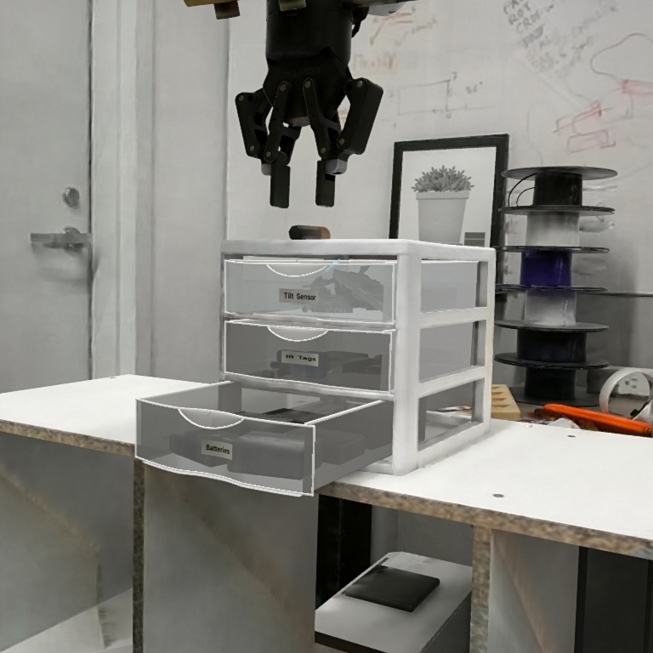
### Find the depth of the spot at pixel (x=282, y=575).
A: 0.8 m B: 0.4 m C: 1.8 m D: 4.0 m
A

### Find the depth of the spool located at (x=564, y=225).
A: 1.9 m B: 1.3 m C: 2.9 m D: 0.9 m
B

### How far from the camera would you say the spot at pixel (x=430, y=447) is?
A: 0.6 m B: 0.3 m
A

